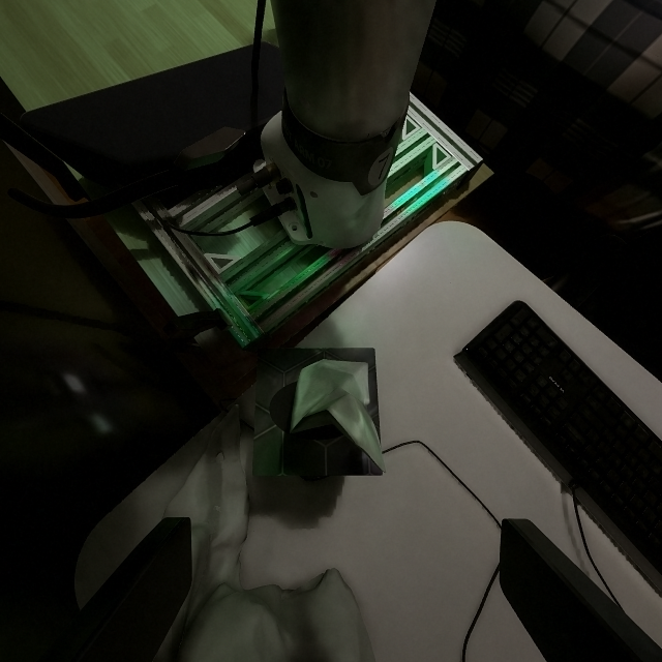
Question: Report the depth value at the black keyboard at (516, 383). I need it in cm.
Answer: 30.3 centimetres.

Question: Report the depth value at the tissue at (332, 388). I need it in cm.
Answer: 14.8 centimetres.

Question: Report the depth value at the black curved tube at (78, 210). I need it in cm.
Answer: 30.0 centimetres.

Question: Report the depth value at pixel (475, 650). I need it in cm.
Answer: 26.0 centimetres.

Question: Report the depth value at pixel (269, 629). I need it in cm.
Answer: 18.9 centimetres.

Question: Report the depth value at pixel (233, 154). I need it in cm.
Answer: 30.8 centimetres.

